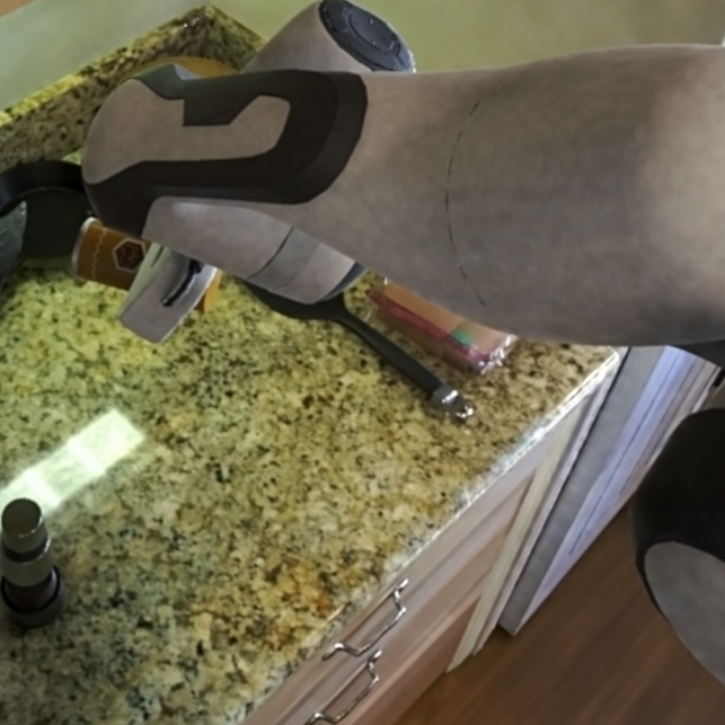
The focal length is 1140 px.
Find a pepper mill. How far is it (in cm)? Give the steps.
Location: (38, 608)
Opposite edges: (0, 602), (64, 587)
Size in the image = √((64 - 0)² + (602 - 587)²) = 66 px
True size ≈ 5.6 cm
Distance = focal length · true size / size in the image = 1140 · 5.6 / 66 = 96.7 cm
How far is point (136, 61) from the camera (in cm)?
138.6
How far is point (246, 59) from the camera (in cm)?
141.9
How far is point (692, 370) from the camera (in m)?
1.721
